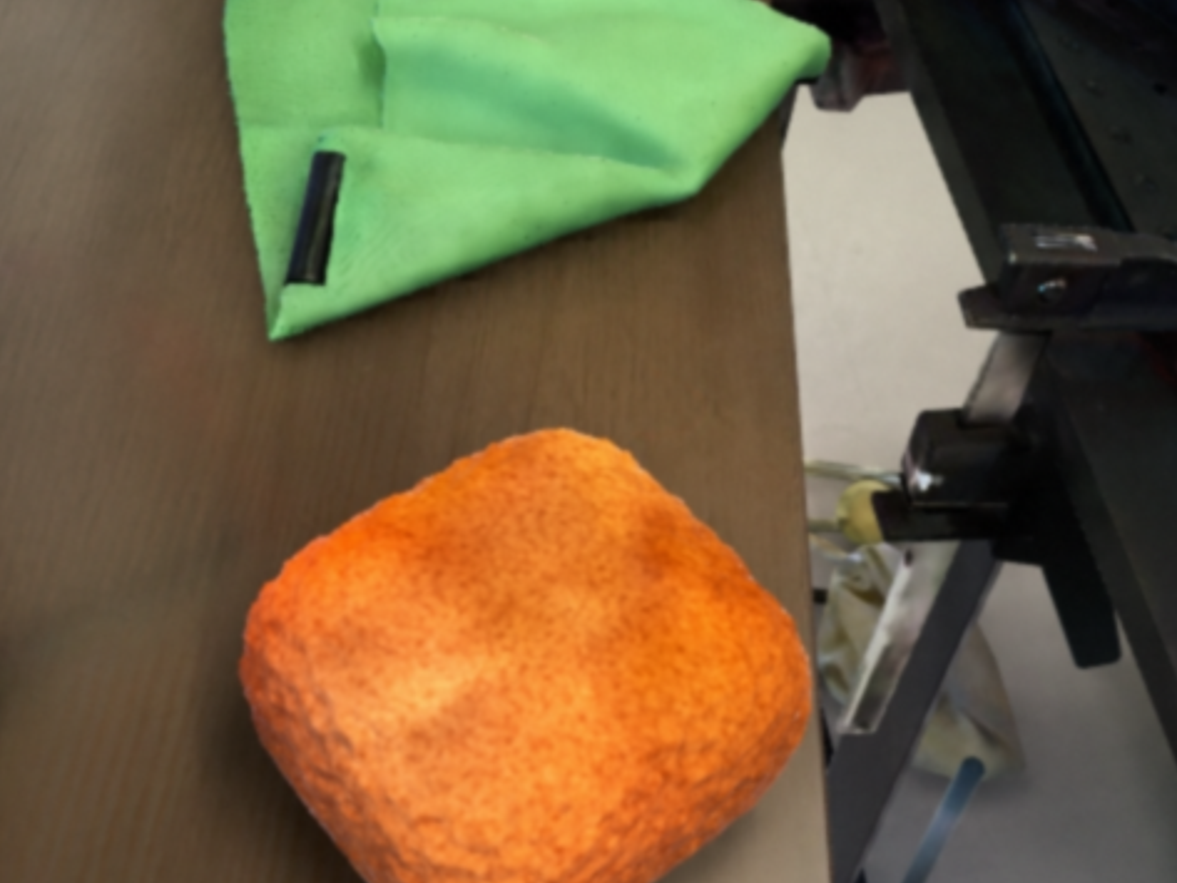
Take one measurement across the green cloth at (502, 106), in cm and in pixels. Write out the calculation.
True size ≈ 19.6 cm
Edge pixels: (241, 151), (830, 51)
Size in pixels = √((830 - 241)² + (151 - 51)²) = 597 px
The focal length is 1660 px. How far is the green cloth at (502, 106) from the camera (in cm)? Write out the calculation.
Depth = focal length · true size / size in pixels = 1660 · 19.6 / 597 = 54.5 cm
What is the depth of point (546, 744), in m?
0.329
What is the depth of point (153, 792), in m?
0.375
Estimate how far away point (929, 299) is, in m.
1.576
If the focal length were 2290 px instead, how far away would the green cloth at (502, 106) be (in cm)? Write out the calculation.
Depth = focal length · true size / size in pixels = 2290 · 19.6 / 597 = 75.2 cm
